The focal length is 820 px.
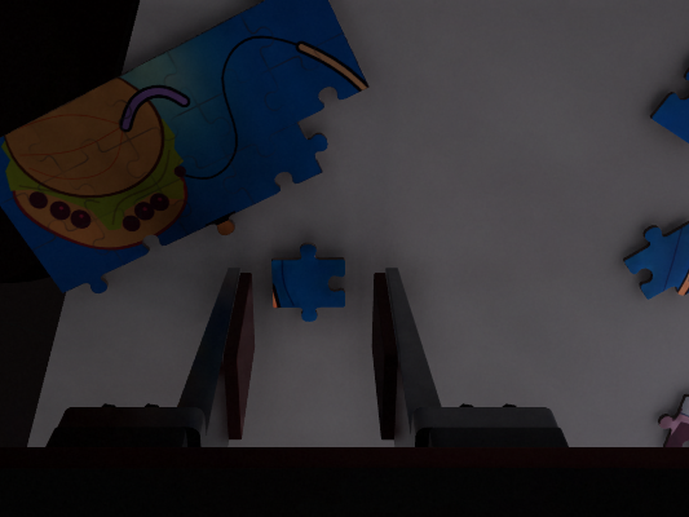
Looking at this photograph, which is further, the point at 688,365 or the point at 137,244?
the point at 688,365

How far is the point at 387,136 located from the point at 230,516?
11.8cm

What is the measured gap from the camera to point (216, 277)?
0.228 m

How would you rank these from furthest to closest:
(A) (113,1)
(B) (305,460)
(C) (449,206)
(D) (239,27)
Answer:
(A) (113,1), (C) (449,206), (D) (239,27), (B) (305,460)

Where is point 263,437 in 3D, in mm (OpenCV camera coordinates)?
(-25, 55, 253)

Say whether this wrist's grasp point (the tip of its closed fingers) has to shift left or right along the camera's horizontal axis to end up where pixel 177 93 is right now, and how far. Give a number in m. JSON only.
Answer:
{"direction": "left", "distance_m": 0.033}

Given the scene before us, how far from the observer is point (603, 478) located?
130mm

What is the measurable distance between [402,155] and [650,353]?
97mm

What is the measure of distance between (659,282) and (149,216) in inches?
5.56

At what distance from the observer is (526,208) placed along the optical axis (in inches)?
8.72

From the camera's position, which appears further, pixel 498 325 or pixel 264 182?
pixel 498 325

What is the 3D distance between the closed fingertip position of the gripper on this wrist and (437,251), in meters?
0.038

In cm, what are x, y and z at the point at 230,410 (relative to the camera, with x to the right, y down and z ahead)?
(-2.6, 3.4, 18.5)

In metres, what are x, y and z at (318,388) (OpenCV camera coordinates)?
(-0.008, 0.039, 0.245)

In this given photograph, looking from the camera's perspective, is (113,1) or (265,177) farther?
(113,1)

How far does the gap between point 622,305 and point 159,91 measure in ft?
0.460

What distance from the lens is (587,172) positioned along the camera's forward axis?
0.714 ft

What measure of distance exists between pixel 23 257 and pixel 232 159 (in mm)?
223

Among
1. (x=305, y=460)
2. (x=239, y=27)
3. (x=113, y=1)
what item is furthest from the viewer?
(x=113, y=1)

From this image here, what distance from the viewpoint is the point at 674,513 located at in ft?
0.404

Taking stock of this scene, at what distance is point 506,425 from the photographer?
5.75 inches

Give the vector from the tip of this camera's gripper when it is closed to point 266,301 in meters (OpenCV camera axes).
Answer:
(-0.013, -0.002, 0.010)

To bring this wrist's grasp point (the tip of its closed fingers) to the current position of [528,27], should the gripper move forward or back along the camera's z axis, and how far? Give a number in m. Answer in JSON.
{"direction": "back", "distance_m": 0.021}

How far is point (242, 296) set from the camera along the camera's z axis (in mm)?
203

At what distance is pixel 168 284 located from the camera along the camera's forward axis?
0.750 feet

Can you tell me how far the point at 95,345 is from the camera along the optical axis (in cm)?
23.7

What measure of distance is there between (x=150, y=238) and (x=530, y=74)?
0.108 metres
